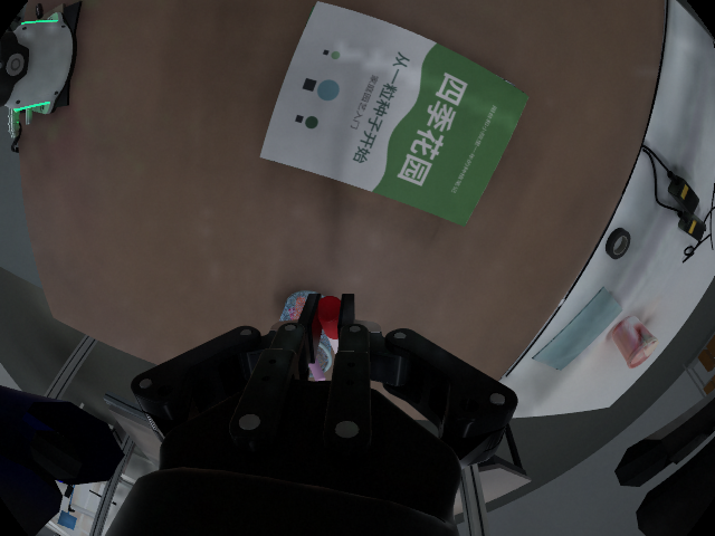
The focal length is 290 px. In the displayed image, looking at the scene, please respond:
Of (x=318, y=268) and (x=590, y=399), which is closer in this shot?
(x=318, y=268)

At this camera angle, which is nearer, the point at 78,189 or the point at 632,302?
the point at 78,189

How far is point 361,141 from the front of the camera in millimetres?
271

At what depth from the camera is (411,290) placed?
448mm

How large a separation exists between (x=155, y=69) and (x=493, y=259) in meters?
0.563

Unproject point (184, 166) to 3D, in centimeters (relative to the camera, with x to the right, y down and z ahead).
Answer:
(-23.9, -14.0, 34.0)

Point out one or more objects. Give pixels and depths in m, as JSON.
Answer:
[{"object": "pale teal rectangular sheet", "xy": [580, 340], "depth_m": 0.523}, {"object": "black tape roll", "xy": [613, 255], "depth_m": 0.392}, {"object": "mesh pen cup", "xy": [294, 297], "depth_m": 0.442}]

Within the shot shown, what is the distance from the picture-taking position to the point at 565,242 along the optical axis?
0.396m

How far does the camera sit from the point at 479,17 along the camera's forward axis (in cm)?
23.6

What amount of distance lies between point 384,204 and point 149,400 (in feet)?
1.129

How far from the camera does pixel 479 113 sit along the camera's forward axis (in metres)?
0.250

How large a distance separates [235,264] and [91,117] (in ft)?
1.178

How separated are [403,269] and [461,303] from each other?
0.123m

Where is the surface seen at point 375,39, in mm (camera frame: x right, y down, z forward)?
(17, -214, 216)

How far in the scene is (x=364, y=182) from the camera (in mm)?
295

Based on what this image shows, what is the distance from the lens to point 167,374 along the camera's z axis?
3.24 inches

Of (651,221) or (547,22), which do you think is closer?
(547,22)

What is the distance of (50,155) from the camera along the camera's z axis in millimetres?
300
